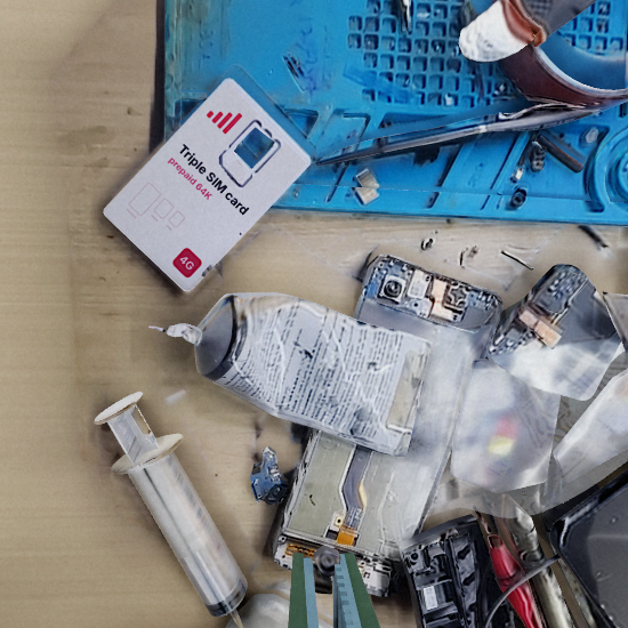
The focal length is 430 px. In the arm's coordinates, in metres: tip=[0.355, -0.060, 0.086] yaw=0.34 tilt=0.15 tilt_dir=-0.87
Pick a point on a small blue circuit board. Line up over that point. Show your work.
Small blue circuit board: at (266, 485)
Going straight down, the gripper lands at: (304, 483)
Offset right in the image: about -0.020 m
Offset up in the image: about -0.002 m
Image right, in the arm's axes = (cos(yaw), sin(yaw)) = (cos(0.34), sin(0.34)) = (0.943, 0.333)
Image up, in the arm's axes = (-sin(yaw), cos(yaw)) = (-0.333, 0.943)
Move = offset right * image right + offset up * image up = -0.020 * (0.943, 0.333) + (-0.002) * (-0.333, 0.943) = (-0.018, -0.009) m
Target = tip + move = (0.355, -0.060) + (-0.018, -0.009) = (0.337, -0.069) m
Distance to move = sqrt((-0.018)^2 + (-0.009)^2) = 0.02012 m
Lined up before the move (within 0.02 m)? 0.02012 >= 0.02, so no
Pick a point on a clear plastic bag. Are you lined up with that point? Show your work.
Clear plastic bag: at (570, 443)
Going straight down, the gripper lands at: (304, 483)
Offset right in the image: about 0.119 m
Offset up in the image: about 0.029 m
Image right, in the arm's axes = (cos(yaw), sin(yaw)) = (cos(0.34), sin(0.34)) = (0.943, 0.333)
Image up, in the arm's axes = (-sin(yaw), cos(yaw)) = (-0.333, 0.943)
Move = offset right * image right + offset up * image up = 0.119 * (0.943, 0.333) + 0.029 * (-0.333, 0.943) = (0.103, 0.067) m
Target = tip + move = (0.355, -0.060) + (0.103, 0.067) = (0.458, 0.007) m
Distance to move = sqrt(0.103^2 + 0.067^2) = 0.123 m
Lined up (within 0.02 m)? 0.123 >= 0.02, so no
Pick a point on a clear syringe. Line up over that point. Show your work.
Clear syringe: at (224, 584)
Going straight down, the gripper lands at: (304, 483)
Offset right in the image: about -0.040 m
Offset up in the image: about -0.041 m
Image right, in the arm's axes = (cos(yaw), sin(yaw)) = (cos(0.34), sin(0.34)) = (0.943, 0.333)
Image up, in the arm's axes = (-sin(yaw), cos(yaw)) = (-0.333, 0.943)
Move = offset right * image right + offset up * image up = -0.040 * (0.943, 0.333) + (-0.041) * (-0.333, 0.943) = (-0.024, -0.052) m
Target = tip + move = (0.355, -0.060) + (-0.024, -0.052) = (0.331, -0.112) m
Distance to move = sqrt((-0.024)^2 + (-0.052)^2) = 0.057 m
Lined up before the move (within 0.02 m)? 0.057 >= 0.02, so no
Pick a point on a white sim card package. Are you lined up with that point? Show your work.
White sim card package: at (180, 225)
Going straight down, the gripper lands at: (304, 483)
Offset right in the image: about -0.059 m
Offset up in the image: about 0.129 m
Image right, in the arm's axes = (cos(yaw), sin(yaw)) = (cos(0.34), sin(0.34)) = (0.943, 0.333)
Image up, in the arm's axes = (-sin(yaw), cos(yaw)) = (-0.333, 0.943)
Move = offset right * image right + offset up * image up = -0.059 * (0.943, 0.333) + 0.129 * (-0.333, 0.943) = (-0.099, 0.102) m
Target = tip + move = (0.355, -0.060) + (-0.099, 0.102) = (0.256, 0.042) m
Distance to move = sqrt((-0.099)^2 + 0.102^2) = 0.142 m
Lined up (within 0.02 m)? 0.142 >= 0.02, so no
